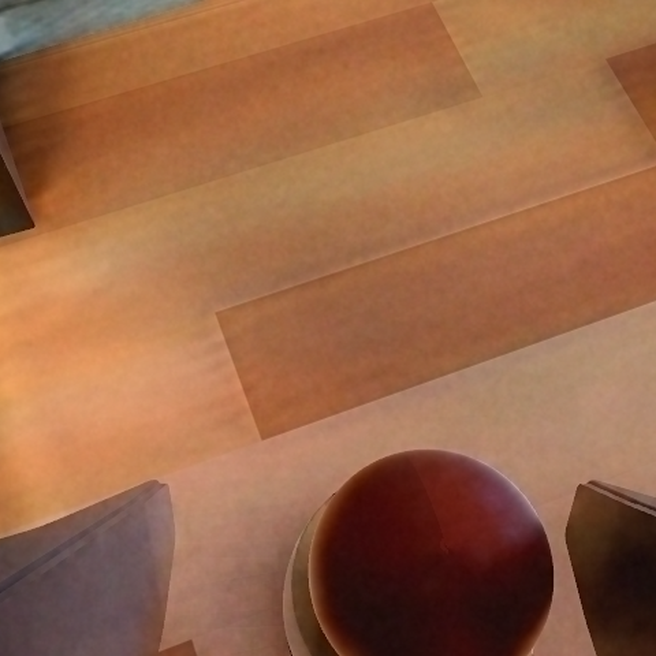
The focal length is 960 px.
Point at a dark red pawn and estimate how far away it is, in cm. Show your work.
Location: (435, 536)
Endpoints: (310, 552), (550, 552)
Size in pixels = 550 - 310 = 240 px
True size ~ 2.9 cm
Depth = focal length * true size / size in pixels = 960 * 2.9 / 240 = 11.6 cm
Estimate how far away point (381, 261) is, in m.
0.20
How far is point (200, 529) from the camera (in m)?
0.18
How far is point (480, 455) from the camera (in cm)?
18.7
